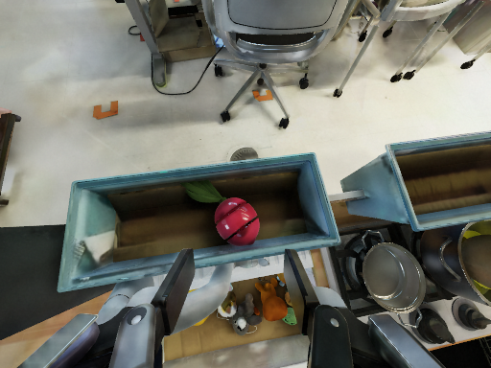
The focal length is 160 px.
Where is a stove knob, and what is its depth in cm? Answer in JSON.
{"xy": [428, 329], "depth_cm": 26.0}
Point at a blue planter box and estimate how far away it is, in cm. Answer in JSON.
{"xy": [427, 197], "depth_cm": 20.6}
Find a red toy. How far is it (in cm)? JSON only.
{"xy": [229, 220], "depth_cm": 16.0}
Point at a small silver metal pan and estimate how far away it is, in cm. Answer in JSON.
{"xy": [391, 286], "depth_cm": 26.8}
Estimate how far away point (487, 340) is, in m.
0.675
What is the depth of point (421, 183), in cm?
21.0
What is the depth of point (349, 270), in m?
0.292
